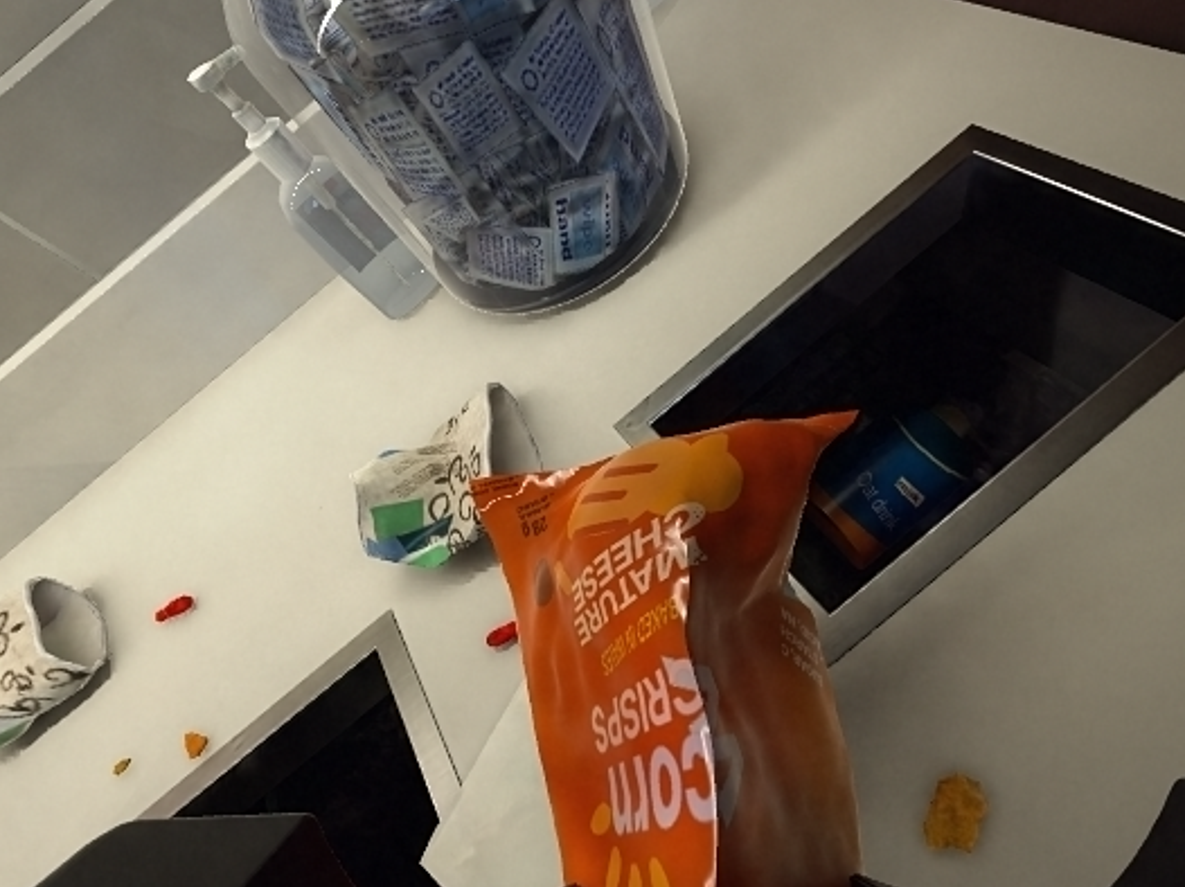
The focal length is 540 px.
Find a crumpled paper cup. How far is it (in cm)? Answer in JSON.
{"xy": [487, 431], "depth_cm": 30.4}
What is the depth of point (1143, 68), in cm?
31.0
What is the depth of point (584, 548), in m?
0.138
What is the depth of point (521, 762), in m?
0.271
